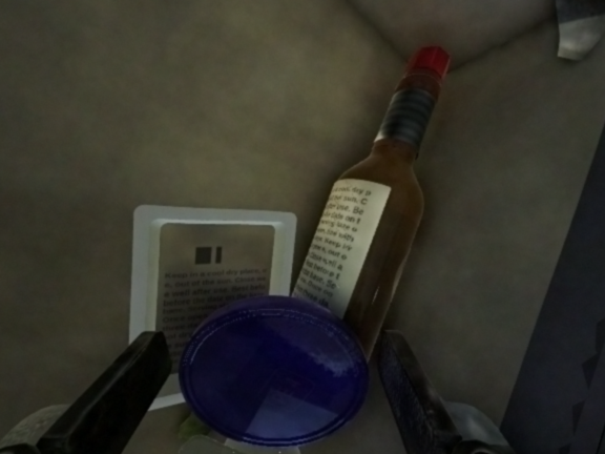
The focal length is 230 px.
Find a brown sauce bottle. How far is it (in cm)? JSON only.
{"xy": [371, 261], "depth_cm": 10.4}
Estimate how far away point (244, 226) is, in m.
0.124
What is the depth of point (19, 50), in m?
0.082
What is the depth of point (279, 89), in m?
0.123
